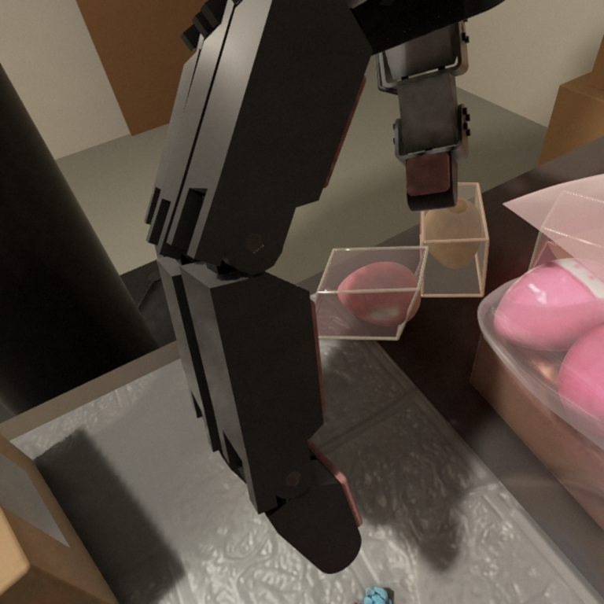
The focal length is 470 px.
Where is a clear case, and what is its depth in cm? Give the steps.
Position in the image: (366, 286)
Edges: (317, 291), (420, 293)
Apparent size = sqrt((420 - 317)^2 + (293 - 291)^2) = 103 px
True size: about 6.2 cm
Distance from the camera = focal length * true size / apparent size = 470 * 6.2 / 103 = 28.3 cm
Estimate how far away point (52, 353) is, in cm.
41.6
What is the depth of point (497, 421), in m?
0.267
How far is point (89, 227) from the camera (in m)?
0.434
